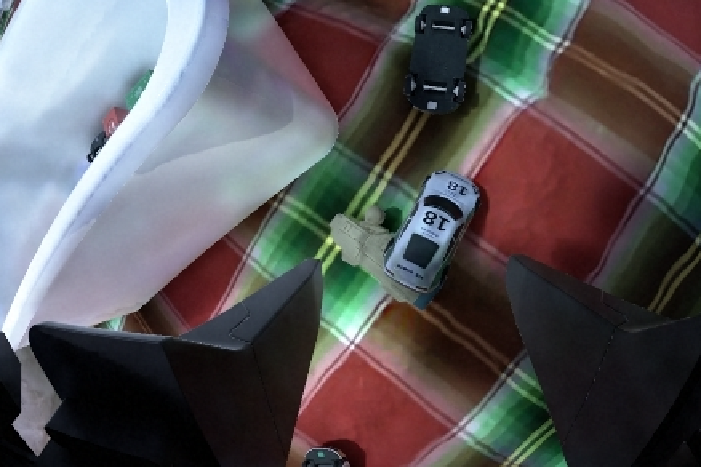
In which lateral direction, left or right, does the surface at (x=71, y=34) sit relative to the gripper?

Left

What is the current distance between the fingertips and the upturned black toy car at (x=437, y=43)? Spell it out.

One hundred eighteen millimetres

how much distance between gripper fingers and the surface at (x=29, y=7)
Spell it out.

Two hundred fifty-one millimetres

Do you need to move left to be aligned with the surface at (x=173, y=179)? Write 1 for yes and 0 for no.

1

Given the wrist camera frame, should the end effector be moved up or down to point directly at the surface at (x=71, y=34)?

Up

